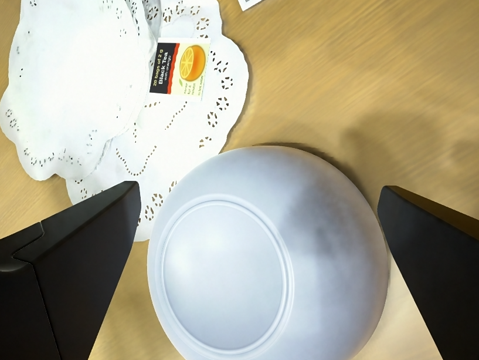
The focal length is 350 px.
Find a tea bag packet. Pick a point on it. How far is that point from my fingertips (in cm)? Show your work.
Where the fingertips would meet: pixel (260, 198), depth ≈ 11.4 cm
Tea bag packet: pixel (187, 57), depth ≈ 30.6 cm
Forward = object depth - fingertip depth = 30.6 - 11.4 = 19.2 cm
Right of the fingertips ≈ -5.5 cm
Down from the fingertips ≈ -10.9 cm
Straight-line distance = sqrt(forward^2 + right^2 + down^2) = sqrt(19.2^2 + (-5.5)^2 + (-10.9)^2) = 22.8 cm
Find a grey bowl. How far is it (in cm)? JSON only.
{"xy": [247, 246], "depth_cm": 19.6}
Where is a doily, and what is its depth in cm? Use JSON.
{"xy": [87, 49], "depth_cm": 37.5}
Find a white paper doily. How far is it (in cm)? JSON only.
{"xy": [179, 153], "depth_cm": 30.7}
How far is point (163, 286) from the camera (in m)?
0.222
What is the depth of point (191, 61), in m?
0.303
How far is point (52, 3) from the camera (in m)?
0.397
